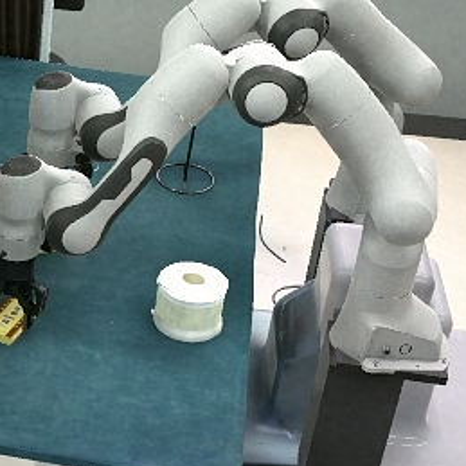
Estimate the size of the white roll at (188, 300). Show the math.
Actual size: about 15.3 cm
Opposite edges: (182, 341), (195, 262)
Size in pixels = sqrt((195 - 182)^2 + (341 - 262)^2) = 80 px
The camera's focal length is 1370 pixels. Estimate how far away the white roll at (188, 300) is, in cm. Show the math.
Distance = focal length * actual size / size in pixels = 1370 * 15.3 / 80 = 262.0 cm
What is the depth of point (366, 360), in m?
2.521
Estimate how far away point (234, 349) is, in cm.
255.4
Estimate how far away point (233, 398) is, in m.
2.439
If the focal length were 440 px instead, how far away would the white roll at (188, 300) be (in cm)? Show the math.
Distance = focal length * actual size / size in pixels = 440 * 15.3 / 80 = 84.2 cm
